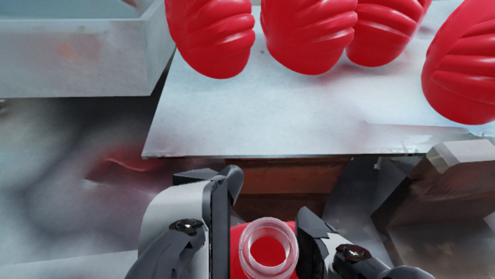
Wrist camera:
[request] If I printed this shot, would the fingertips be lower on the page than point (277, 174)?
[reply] yes
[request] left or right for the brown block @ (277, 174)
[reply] right
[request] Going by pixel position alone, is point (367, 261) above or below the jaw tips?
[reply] below
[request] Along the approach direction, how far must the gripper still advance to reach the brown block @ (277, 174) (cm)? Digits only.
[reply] 12.9
